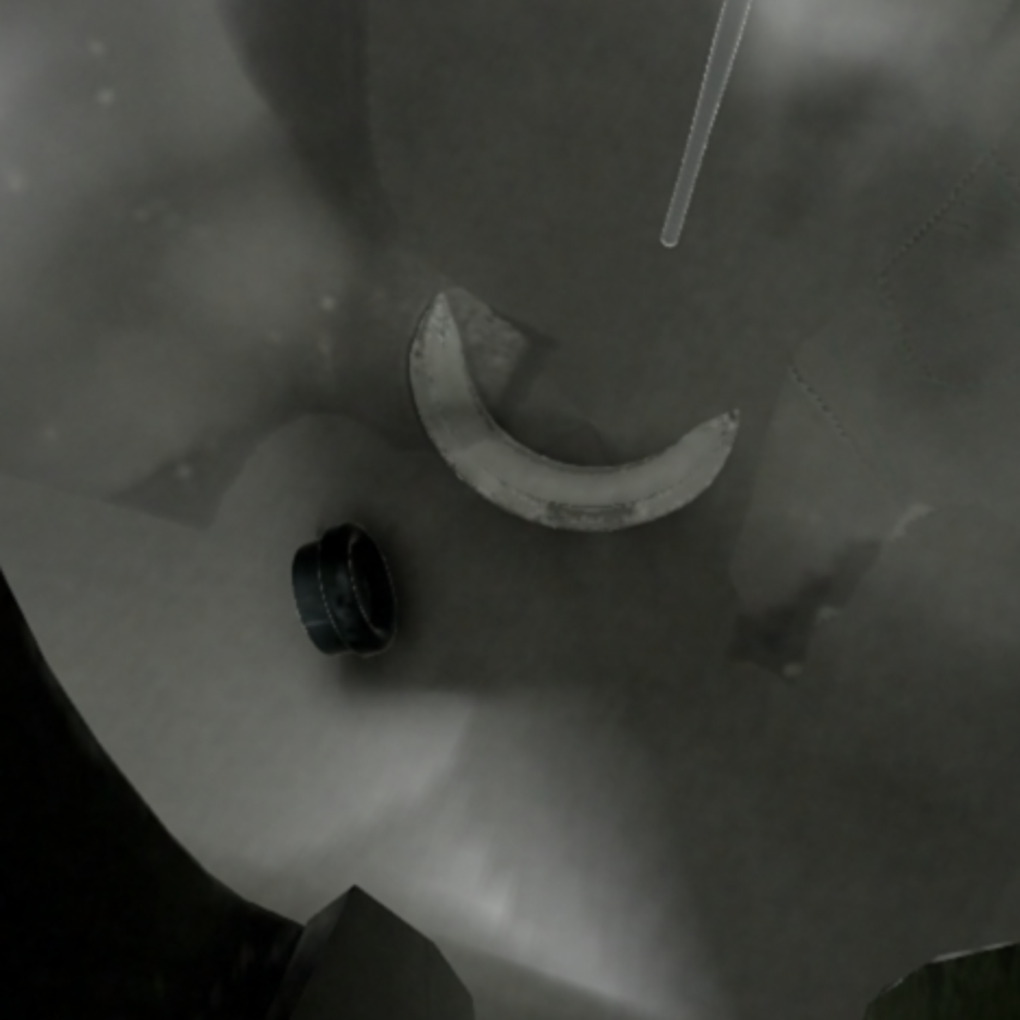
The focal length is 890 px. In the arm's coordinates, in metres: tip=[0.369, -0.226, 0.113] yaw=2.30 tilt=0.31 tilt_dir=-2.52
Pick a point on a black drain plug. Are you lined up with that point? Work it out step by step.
Black drain plug: at (345, 613)
Where the gripper would land: (607, 795)
Gap right in the picture ≈ -0.050 m
Gap up in the picture ≈ 0.038 m
Picture right, in the arm's axes = (cos(yaw), sin(yaw)) = (cos(2.30), sin(2.30)) = (-0.666, 0.746)
Picture up, in the arm's axes = (-sin(yaw), cos(yaw)) = (-0.746, -0.666)
Move = gap right × picture right + gap up × picture up = -0.050 × (-0.666, 0.746) + 0.038 × (-0.746, -0.666) = (0.005, -0.063) m
New position = tip + move = (0.369, -0.226) + (0.005, -0.063) = (0.374, -0.289) m
Distance to move = √(0.005² + (-0.063)²) = 0.063 m
Lined up (within 0.02 m)? 0.063 ≥ 0.02, so no
